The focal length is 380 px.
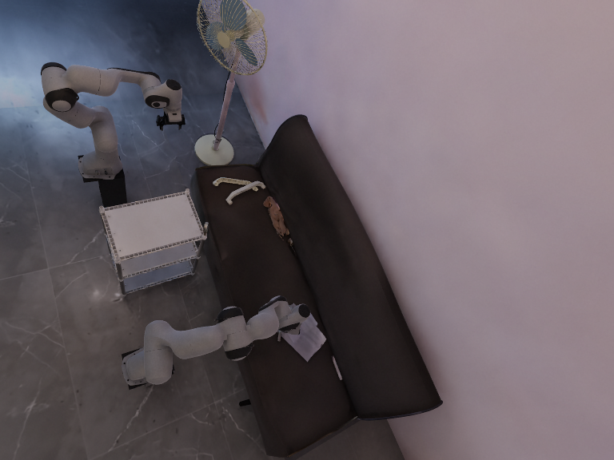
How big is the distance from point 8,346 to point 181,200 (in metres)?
1.205

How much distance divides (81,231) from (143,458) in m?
1.382

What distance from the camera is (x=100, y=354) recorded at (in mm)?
2148

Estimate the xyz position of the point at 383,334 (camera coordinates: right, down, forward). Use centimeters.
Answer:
(40.5, 55.3, 199.8)

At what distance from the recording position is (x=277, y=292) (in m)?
2.345

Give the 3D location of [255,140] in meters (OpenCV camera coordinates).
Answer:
(-0.437, -0.755, 3.191)

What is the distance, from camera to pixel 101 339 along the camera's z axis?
217.9 cm

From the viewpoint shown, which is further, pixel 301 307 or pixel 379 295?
pixel 379 295

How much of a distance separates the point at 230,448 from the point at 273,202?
1.529 m

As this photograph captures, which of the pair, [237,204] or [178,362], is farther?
[237,204]

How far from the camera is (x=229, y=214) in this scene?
2.444 metres

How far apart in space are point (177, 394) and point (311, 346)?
2.708 feet

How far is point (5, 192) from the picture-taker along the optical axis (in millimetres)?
2325

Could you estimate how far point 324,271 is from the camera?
229.3cm

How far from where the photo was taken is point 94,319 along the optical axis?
2.210 metres

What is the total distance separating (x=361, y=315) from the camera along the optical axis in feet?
6.838

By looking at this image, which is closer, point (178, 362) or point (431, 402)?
point (431, 402)
